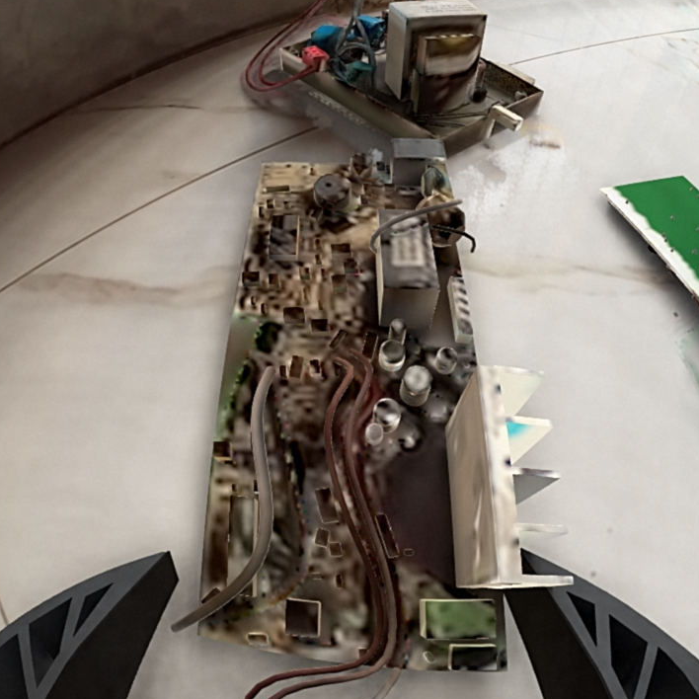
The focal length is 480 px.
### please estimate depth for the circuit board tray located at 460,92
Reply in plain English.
It's about 0.205 m away.

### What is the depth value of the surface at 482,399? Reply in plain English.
Somewhere near 0.092 m.

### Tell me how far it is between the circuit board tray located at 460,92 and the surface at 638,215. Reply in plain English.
Around 0.102 m.

